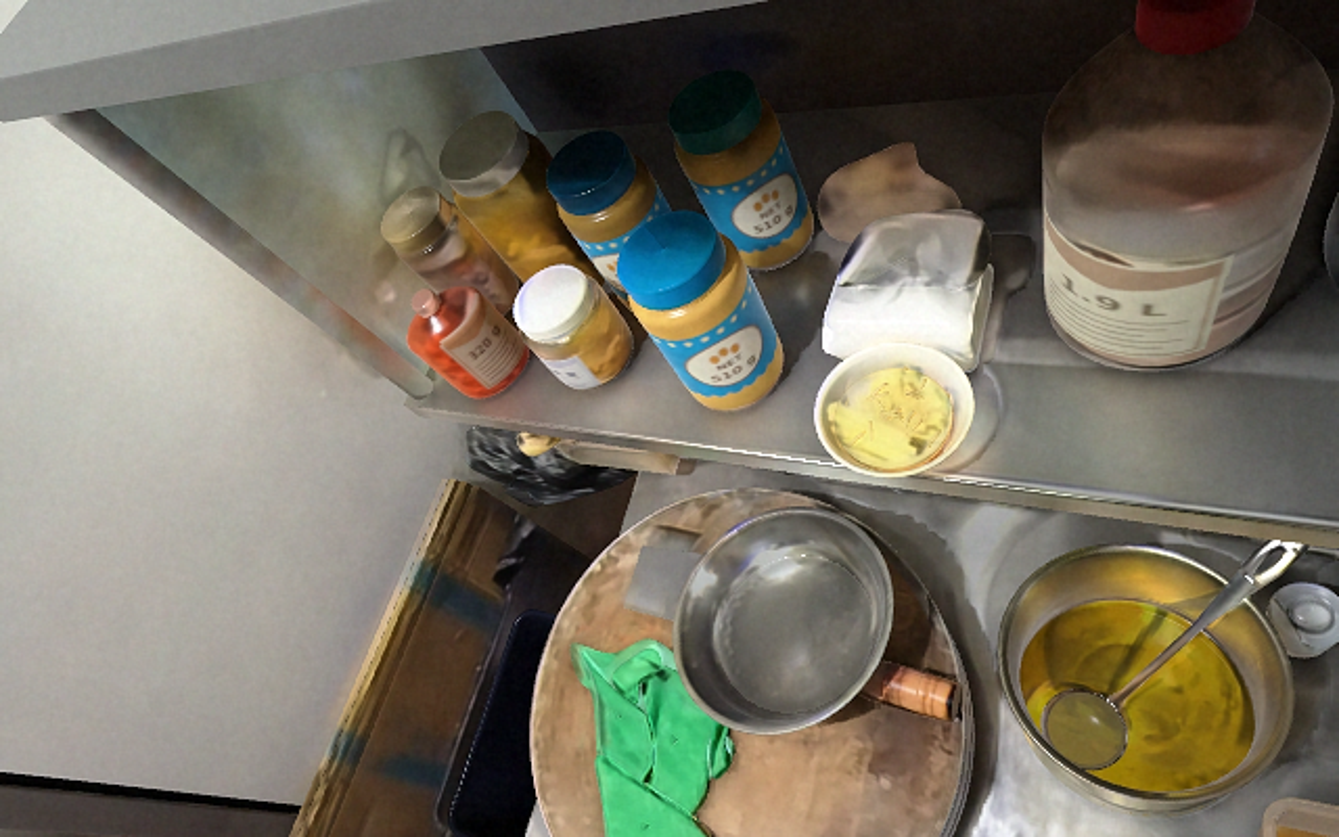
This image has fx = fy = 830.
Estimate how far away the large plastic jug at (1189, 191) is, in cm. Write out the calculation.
Real size ≈ 15.0 cm
Edge pixels: (1042, 142), (1296, 227)
Apparent size = sqrt((1296 - 1042)^2 + (227 - 142)^2) = 268 px
Distance = focal length * real size / apparent size = 830 * 15.0 / 268 = 46.5 cm
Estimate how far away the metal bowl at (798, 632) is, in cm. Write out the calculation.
Real size ≈ 20.3 cm
Edge pixels: (782, 509), (782, 734)
Apparent size = 734 - 509 = 225 px
Distance = focal length * real size / apparent size = 830 * 20.3 / 225 = 74.9 cm
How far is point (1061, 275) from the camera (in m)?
0.546
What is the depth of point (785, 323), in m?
0.721
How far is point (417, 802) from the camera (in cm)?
109.8
